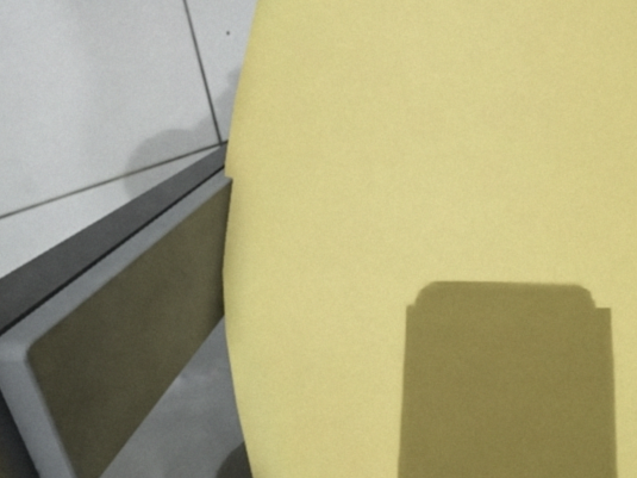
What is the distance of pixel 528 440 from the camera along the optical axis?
65mm

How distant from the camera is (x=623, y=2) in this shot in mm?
64

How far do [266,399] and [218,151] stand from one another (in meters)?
0.039

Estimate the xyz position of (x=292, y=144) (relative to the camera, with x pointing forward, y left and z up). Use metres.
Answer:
(0.077, 0.002, 0.014)

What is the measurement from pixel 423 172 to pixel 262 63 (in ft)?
0.099

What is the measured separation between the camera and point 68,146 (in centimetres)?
123.0

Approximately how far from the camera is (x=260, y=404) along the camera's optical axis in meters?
0.076

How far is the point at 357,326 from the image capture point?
73 millimetres

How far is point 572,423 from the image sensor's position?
0.063 m

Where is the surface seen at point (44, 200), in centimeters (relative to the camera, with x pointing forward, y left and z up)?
(123.5, 49.9, 9.9)

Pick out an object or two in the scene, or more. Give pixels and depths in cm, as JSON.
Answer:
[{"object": "yellow cheese block", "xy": [417, 262], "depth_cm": 7.1}]

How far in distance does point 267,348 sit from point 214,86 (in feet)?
3.718

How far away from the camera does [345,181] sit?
7.5 cm

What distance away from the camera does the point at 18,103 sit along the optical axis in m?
1.273

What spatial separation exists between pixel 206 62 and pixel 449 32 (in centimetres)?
115.7
